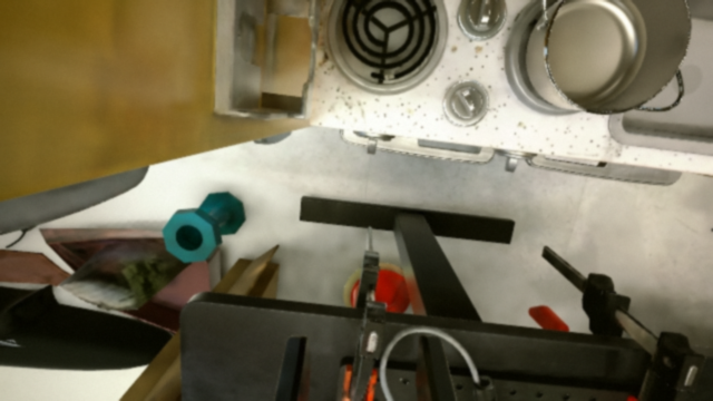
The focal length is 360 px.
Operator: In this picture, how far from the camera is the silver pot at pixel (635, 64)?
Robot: Approximately 15.0in
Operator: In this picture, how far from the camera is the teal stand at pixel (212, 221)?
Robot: Approximately 33.5in
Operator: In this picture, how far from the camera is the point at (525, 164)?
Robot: Approximately 39.5in
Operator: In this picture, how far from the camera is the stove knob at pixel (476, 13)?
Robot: Approximately 15.3in
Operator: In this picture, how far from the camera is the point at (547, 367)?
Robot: Approximately 13.6in
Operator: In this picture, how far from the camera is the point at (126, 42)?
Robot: Approximately 3.7in
